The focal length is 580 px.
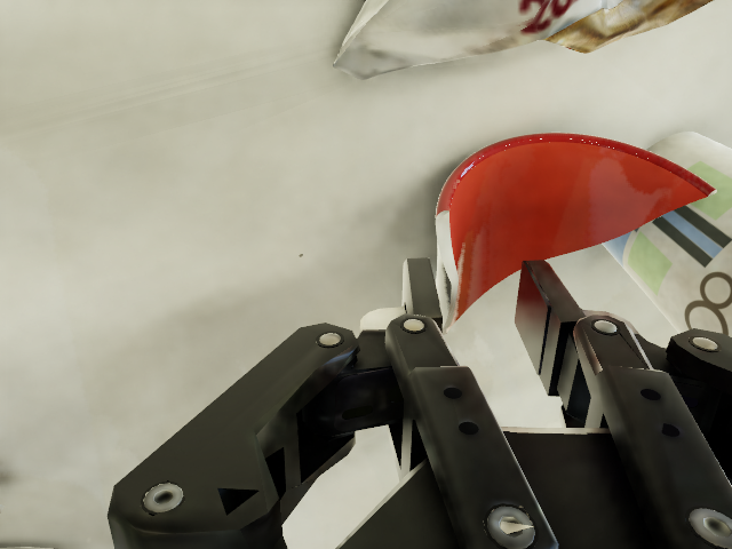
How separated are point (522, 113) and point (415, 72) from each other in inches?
1.77

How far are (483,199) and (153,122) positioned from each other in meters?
0.10

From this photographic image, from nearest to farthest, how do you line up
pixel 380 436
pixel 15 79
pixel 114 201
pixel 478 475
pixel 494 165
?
pixel 478 475, pixel 15 79, pixel 114 201, pixel 494 165, pixel 380 436

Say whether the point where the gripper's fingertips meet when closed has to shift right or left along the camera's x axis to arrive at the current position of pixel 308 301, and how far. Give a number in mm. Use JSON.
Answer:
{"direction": "left", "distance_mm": 50}

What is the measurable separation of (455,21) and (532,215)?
0.10 m

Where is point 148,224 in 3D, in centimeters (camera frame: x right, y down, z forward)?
(-5.5, -1.3, 14.7)

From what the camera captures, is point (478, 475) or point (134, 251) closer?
point (478, 475)

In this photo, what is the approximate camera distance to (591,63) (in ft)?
0.59

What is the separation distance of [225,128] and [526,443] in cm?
9.7

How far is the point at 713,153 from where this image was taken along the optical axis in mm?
210

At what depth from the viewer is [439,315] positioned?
134 millimetres

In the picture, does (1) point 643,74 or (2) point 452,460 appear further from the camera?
(1) point 643,74

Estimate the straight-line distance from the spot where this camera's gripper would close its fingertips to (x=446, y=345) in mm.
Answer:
57

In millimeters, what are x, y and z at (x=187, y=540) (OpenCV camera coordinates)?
(-24, 35, 76)

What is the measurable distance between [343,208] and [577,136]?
3.09 inches

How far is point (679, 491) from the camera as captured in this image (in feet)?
0.25

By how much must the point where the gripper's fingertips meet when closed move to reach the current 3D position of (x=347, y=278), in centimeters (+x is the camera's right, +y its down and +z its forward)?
(-3.7, -0.3, 2.3)

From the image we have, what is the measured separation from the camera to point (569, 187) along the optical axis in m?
0.20

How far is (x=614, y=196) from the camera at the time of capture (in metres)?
0.19

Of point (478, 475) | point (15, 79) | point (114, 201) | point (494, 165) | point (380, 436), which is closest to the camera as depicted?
point (478, 475)

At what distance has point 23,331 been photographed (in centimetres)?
15.1

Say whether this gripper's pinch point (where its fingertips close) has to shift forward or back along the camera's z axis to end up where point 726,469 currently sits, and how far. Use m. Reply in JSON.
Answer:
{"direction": "back", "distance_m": 0.053}

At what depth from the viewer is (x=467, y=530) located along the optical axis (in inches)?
2.84

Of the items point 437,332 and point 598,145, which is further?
point 598,145

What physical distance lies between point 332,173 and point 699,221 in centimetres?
12.8

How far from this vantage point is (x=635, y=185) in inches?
7.30

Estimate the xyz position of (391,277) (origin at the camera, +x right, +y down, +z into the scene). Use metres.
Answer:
(0.009, 0.001, 0.205)
